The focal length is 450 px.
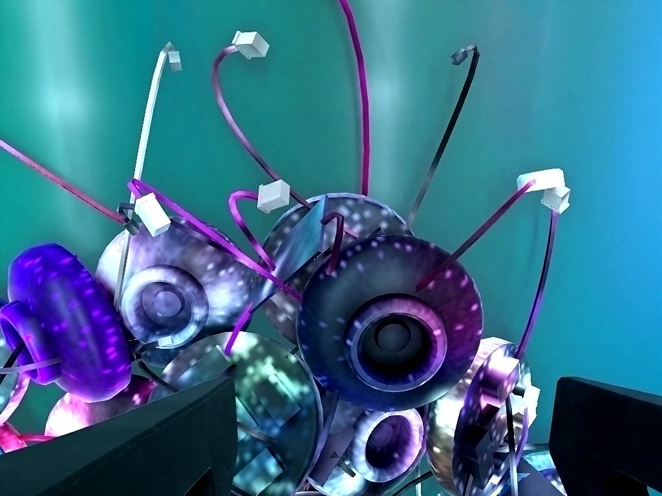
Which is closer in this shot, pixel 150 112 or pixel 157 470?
pixel 157 470

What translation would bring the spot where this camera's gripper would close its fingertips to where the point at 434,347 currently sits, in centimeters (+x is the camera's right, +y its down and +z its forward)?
(1.1, -0.7, 1.7)

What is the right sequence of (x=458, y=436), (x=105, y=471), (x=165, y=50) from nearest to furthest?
(x=105, y=471) < (x=165, y=50) < (x=458, y=436)

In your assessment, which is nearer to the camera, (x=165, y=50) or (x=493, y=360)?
(x=165, y=50)

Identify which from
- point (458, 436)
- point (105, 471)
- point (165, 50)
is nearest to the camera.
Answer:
point (105, 471)

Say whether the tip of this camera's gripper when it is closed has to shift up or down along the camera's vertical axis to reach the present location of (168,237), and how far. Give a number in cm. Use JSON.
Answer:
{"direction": "up", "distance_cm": 3.0}

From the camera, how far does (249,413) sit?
0.337 ft

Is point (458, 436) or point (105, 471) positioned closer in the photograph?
point (105, 471)

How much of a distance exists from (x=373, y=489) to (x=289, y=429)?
34mm

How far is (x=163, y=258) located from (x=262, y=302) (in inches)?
1.09

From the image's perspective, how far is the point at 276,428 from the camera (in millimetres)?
102

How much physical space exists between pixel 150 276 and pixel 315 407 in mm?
50

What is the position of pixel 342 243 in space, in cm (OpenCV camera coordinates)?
(0.3, -0.1, 10.9)

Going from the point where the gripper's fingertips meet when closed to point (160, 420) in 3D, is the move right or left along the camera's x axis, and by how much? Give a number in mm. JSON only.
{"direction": "left", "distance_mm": 27}

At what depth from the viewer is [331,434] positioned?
109 millimetres

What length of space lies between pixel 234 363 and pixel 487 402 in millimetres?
63

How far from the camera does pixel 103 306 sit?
10.0 centimetres

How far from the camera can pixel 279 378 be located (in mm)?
105

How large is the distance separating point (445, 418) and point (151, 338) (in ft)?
0.241

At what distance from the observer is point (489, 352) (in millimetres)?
111

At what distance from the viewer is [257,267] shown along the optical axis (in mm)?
94

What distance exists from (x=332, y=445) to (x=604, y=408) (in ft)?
0.215

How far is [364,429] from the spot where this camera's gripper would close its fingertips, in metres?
0.037

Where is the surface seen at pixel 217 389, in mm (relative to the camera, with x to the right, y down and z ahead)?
(-16, 20, 62)

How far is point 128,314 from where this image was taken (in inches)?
4.32

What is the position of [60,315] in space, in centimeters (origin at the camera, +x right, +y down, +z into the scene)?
(-5.8, 1.5, 9.7)

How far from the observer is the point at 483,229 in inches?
3.38
